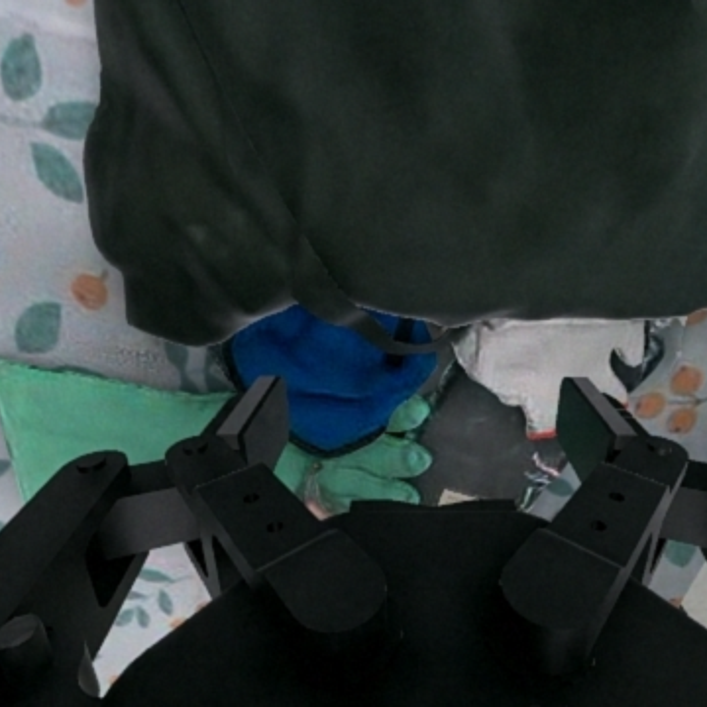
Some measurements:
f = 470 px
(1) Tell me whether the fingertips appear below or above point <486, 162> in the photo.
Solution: Below.
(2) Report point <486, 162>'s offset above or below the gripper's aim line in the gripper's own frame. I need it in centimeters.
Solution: 7.3 centimeters up.
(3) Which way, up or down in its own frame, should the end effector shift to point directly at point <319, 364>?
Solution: Down.
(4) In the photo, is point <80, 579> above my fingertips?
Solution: Nope.
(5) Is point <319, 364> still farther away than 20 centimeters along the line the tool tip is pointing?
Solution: Nope.
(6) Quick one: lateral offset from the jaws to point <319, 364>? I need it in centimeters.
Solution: 6.2 centimeters to the left.
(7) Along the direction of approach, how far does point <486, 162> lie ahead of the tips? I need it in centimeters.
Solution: 7.9 centimeters.
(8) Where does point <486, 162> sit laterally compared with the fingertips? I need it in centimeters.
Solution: 2.9 centimeters to the right.
